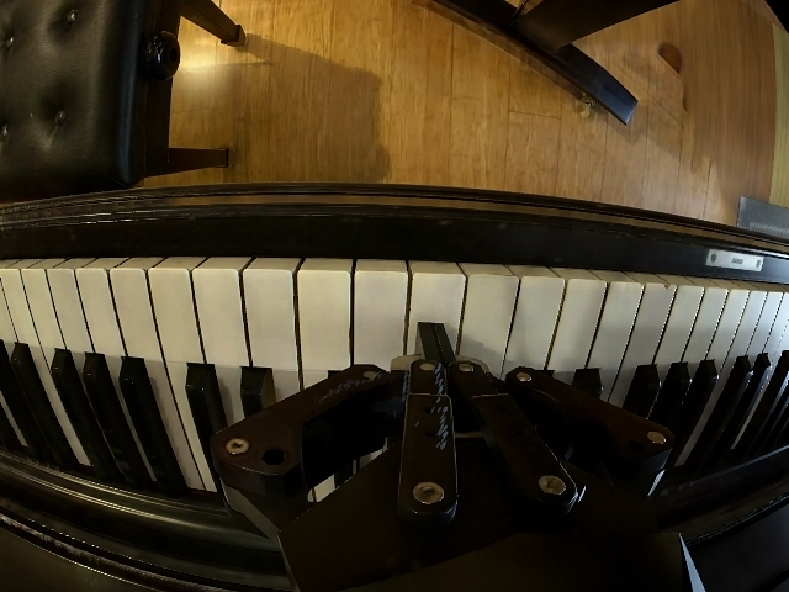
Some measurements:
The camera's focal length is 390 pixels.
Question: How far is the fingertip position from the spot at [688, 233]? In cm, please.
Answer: About 16.9 cm.

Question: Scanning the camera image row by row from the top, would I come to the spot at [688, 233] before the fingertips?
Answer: Yes.

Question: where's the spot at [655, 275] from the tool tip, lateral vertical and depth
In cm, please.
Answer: 13.1 cm to the right, 2.6 cm up, 1.9 cm forward.

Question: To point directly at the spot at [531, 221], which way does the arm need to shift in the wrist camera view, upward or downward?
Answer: Up.

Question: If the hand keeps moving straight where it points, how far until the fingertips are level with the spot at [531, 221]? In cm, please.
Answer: About 2.2 cm.

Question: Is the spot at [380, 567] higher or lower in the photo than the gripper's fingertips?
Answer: Lower.

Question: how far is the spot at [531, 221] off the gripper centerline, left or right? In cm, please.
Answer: 5.2 cm to the right.

